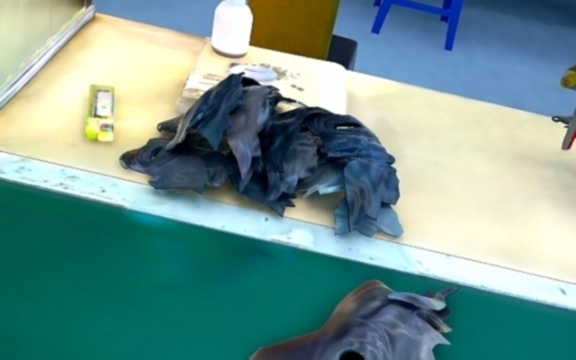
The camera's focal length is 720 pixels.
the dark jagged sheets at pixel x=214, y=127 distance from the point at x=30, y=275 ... 197 mm
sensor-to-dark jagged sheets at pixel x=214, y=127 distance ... 624 mm
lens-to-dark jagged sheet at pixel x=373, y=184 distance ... 637 mm
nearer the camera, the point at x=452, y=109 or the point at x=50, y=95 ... The point at x=50, y=95
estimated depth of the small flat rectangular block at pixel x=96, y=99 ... 710 mm
